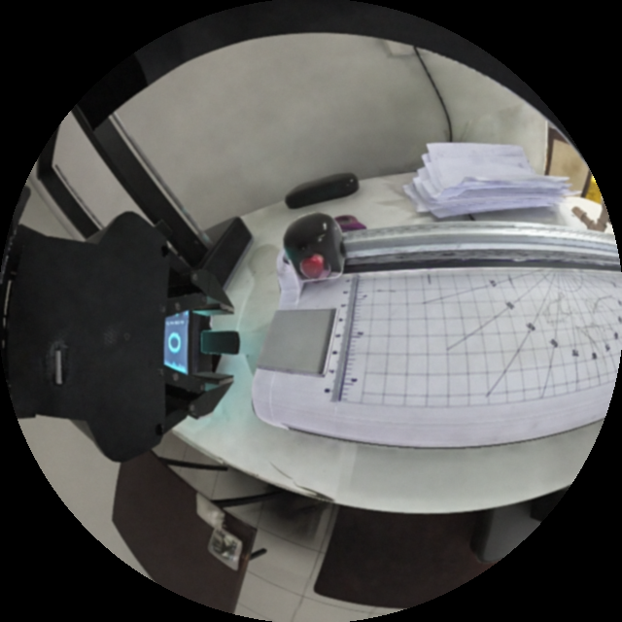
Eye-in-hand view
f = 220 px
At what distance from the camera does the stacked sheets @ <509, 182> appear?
146 mm
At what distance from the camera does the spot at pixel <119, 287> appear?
49 mm
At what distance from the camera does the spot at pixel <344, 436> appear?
95 mm
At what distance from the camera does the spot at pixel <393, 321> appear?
110 mm
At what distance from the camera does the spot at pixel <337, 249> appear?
132 mm
